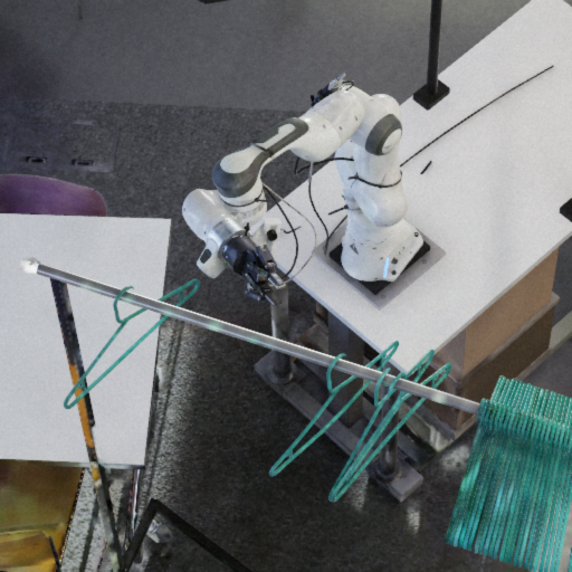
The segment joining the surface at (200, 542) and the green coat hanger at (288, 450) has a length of one hundred thirty-eight centimetres.
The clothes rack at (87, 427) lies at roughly four hundred eighty-four centimetres from the camera.
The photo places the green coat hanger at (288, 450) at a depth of four hundred twenty-five centimetres.
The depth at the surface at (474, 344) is five hundred forty-seven centimetres.
